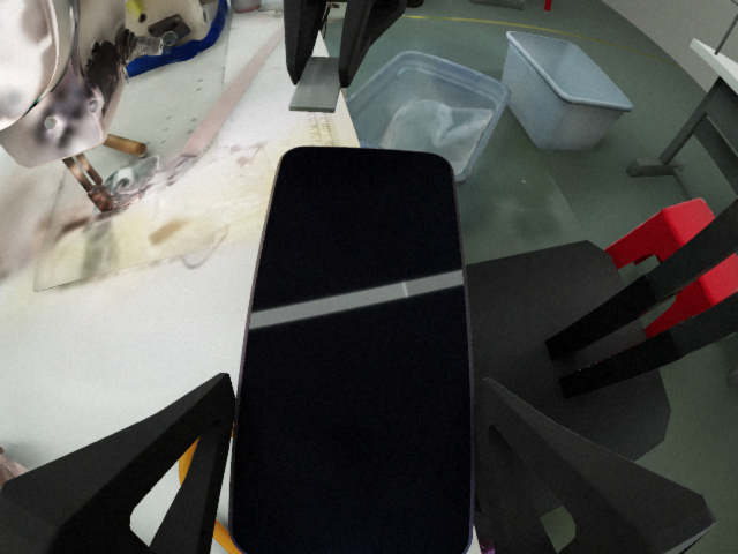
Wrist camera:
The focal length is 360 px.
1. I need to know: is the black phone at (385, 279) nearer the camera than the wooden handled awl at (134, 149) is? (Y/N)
Y
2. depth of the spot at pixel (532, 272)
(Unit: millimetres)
826
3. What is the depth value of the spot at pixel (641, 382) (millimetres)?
702
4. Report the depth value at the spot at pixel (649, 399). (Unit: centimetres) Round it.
68
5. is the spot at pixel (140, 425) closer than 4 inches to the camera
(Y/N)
Y
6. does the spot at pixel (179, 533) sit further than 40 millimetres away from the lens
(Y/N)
Y
